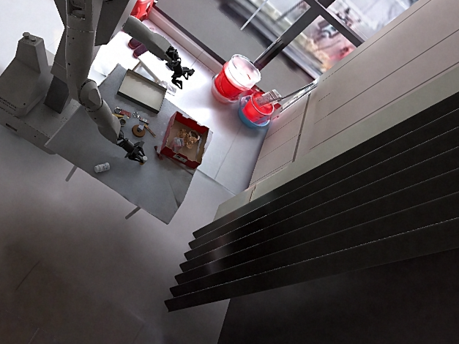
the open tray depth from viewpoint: 7.9 ft
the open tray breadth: 1.0 ft
